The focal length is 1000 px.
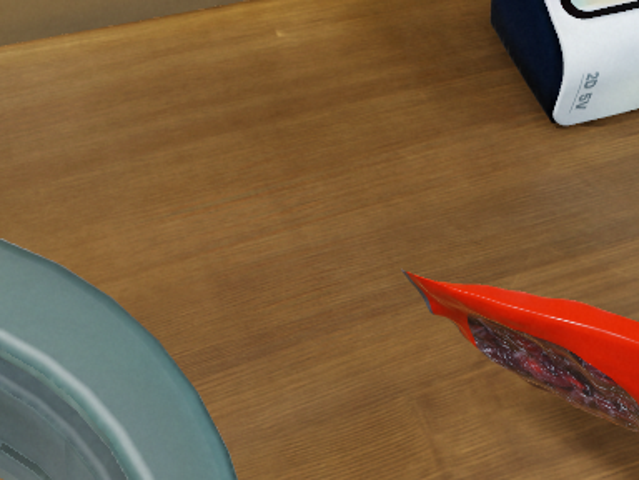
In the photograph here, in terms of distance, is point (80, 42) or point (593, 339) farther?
point (80, 42)

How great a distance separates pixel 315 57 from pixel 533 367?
0.292 metres

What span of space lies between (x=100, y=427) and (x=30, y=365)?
1.6cm

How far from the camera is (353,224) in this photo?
1.752 ft

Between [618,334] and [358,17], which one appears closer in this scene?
[618,334]

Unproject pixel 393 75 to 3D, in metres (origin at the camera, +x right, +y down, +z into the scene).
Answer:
(0.044, -0.098, 0.601)

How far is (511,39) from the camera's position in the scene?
1.967 feet

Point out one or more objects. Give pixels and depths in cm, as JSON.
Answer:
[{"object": "red candy bag", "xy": [616, 355], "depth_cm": 31.9}]

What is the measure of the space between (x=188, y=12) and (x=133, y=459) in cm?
49.7

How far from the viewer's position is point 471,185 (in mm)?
557

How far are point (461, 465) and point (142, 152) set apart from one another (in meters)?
0.238

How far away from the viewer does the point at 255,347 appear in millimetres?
485

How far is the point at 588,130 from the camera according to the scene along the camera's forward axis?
590mm

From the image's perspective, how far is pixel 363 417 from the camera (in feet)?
1.539

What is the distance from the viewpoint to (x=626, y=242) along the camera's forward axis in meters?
0.545

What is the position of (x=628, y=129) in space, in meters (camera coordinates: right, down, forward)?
(0.182, -0.065, 0.594)

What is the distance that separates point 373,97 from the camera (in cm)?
58.9

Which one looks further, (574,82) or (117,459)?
(574,82)
